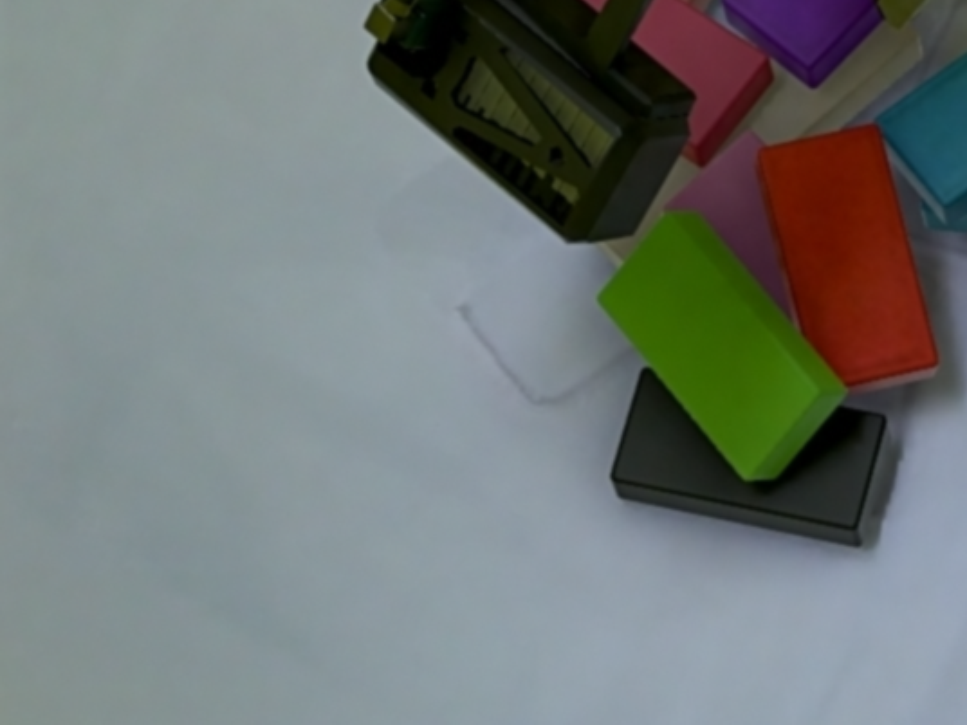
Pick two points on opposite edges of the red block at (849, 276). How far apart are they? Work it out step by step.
True size ≈ 6.1 cm
Opposite edges: (814, 135), (878, 389)
Apparent size = √((878 − 814)² + (389 − 135)²) = 262 px
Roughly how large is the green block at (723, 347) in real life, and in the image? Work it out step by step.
True size ≈ 6.1 cm
Opposite edges: (637, 245), (804, 444)
Apparent size = √((804 − 637)² + (444 − 245)²) = 260 px
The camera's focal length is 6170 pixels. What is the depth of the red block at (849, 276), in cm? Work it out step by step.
Depth = focal length × true size / apparent size = 6170 × 6.1 / 262 = 143.7 cm
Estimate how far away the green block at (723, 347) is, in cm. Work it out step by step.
Depth = focal length × true size / apparent size = 6170 × 6.1 / 260 = 144.8 cm
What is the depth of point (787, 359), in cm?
140.2
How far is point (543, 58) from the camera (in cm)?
132.1
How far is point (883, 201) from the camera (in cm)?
142.7
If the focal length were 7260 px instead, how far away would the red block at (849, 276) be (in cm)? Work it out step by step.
Depth = focal length × true size / apparent size = 7260 × 6.1 / 262 = 169.0 cm
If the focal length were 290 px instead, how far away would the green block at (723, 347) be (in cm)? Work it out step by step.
Depth = focal length × true size / apparent size = 290 × 6.1 / 260 = 6.8 cm
